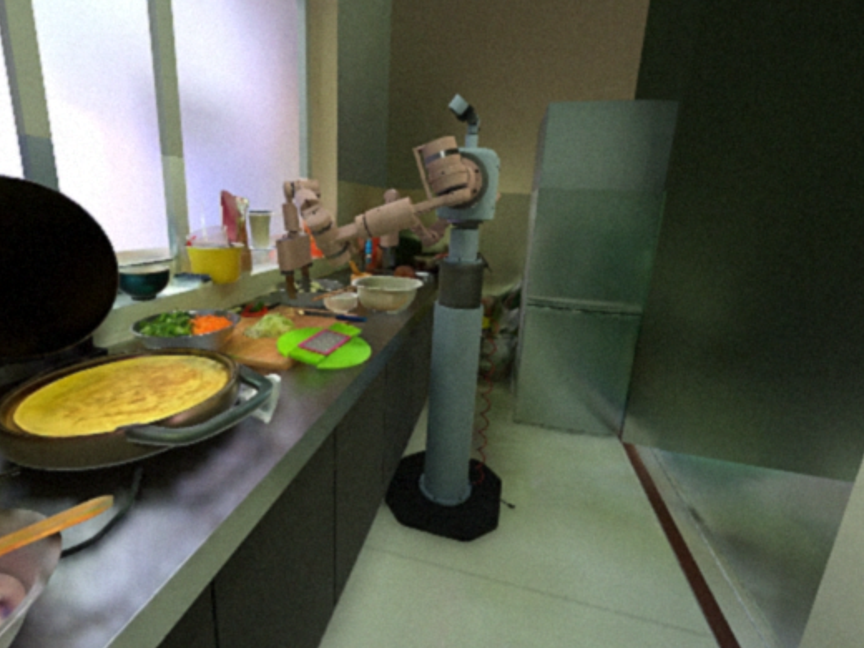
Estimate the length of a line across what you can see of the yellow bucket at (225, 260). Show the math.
Real size ≈ 21.1 cm
Edges: (192, 231), (237, 279)
Apparent size = √((237 - 192)² + (279 - 231)²) = 66 px
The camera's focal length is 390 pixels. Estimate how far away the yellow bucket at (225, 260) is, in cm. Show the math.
Distance = focal length · real size / apparent size = 390 · 21.1 / 66 = 124.7 cm
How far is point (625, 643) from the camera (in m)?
1.062
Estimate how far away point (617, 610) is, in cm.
115.0
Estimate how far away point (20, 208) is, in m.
0.703
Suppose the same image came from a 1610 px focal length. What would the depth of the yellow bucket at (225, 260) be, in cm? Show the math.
Distance = focal length · real size / apparent size = 1610 · 21.1 / 66 = 514.7 cm
